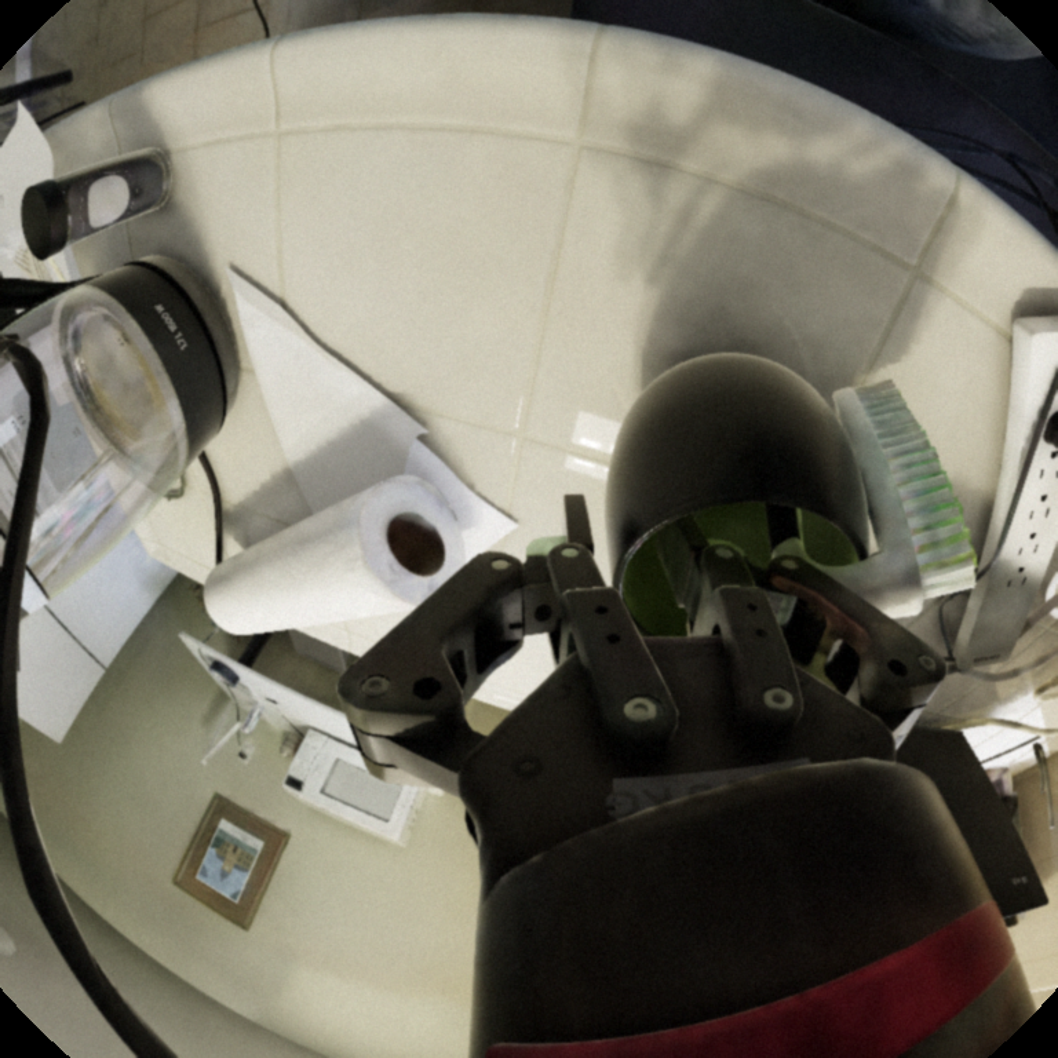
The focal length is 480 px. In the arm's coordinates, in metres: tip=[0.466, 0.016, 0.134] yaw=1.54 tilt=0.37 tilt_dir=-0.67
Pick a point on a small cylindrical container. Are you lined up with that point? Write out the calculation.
Small cylindrical container: at (138, 181)
Spot straight below the gripper: (635, 432)
Offset right in the picture: about -0.278 m
Offset up in the picture: about 0.146 m
Picture right, in the arm's axes = (cos(yaw), sin(yaw)) = (cos(1.54), sin(1.54)) = (0.031, 1.000)
Picture up, in the arm's axes = (-sin(yaw), cos(yaw)) = (-1.000, 0.031)
Move = offset right * picture right + offset up * picture up = -0.278 * (0.031, 1.000) + 0.146 * (-1.000, 0.031) = (-0.155, -0.273) m
Target = tip + move = (0.466, 0.016) + (-0.155, -0.273) = (0.311, -0.257) m
Length of the move = sqrt((-0.155)^2 + (-0.273)^2) = 0.314 m
Lined up (within 0.02 m)? 0.314 >= 0.02, so no
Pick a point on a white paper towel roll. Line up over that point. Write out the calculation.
White paper towel roll: at (309, 569)
Spot straight below the gripper: (635, 432)
Offset right in the picture: about -0.175 m
Offset up in the picture: about -0.095 m
Picture right, in the arm's axes = (cos(yaw), sin(yaw)) = (cos(1.54), sin(1.54)) = (0.031, 1.000)
Picture up, in the arm's axes = (-sin(yaw), cos(yaw)) = (-1.000, 0.031)
Move = offset right * picture right + offset up * picture up = -0.175 * (0.031, 1.000) + (-0.095) * (-1.000, 0.031) = (0.090, -0.178) m
Target = tip + move = (0.466, 0.016) + (0.090, -0.178) = (0.556, -0.162) m
Length of the move = sqrt(0.090^2 + (-0.178)^2) = 0.199 m
Already lined up (within 0.02 m)? 0.199 >= 0.02, so no
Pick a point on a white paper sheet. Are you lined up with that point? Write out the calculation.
White paper sheet: at (316, 433)
Spot straight below the gripper: (635, 432)
Offset right in the picture: about -0.201 m
Offset up in the picture: about -0.046 m
Picture right, in the arm's axes = (cos(yaw), sin(yaw)) = (cos(1.54), sin(1.54)) = (0.031, 1.000)
Picture up, in the arm's axes = (-sin(yaw), cos(yaw)) = (-1.000, 0.031)
Move = offset right * picture right + offset up * picture up = -0.201 * (0.031, 1.000) + (-0.046) * (-1.000, 0.031) = (0.040, -0.202) m
Target = tip + move = (0.466, 0.016) + (0.040, -0.202) = (0.506, -0.186) m
Length of the move = sqrt(0.040^2 + (-0.202)^2) = 0.206 m
Lined up (within 0.02 m)? 0.206 >= 0.02, so no
